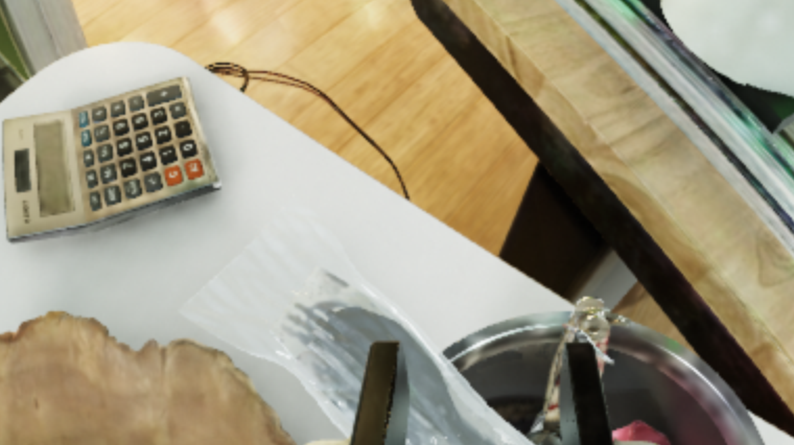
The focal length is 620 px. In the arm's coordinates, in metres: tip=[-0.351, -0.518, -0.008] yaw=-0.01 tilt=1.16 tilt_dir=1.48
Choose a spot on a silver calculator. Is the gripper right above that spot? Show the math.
Silver calculator: pixel (159, 134)
Where the gripper would land: (442, 436)
Offset right in the image ≈ -0.186 m
Offset up in the image ≈ 0.194 m
Image right, in the arm's axes = (cos(yaw), sin(yaw)) = (cos(-0.01), sin(-0.01)) = (1.000, -0.010)
Image up, in the arm's axes = (-sin(yaw), cos(yaw)) = (0.010, 1.000)
Move = offset right × image right + offset up × image up = -0.186 × (1.000, -0.010) + 0.194 × (0.010, 1.000) = (-0.184, 0.196) m
New position = tip + move = (-0.351, -0.518) + (-0.184, 0.196) = (-0.535, -0.322) m
Distance to move = √((-0.184)² + 0.196²) = 0.269 m
Lined up (within 0.02 m)? 0.269 ≥ 0.02, so no
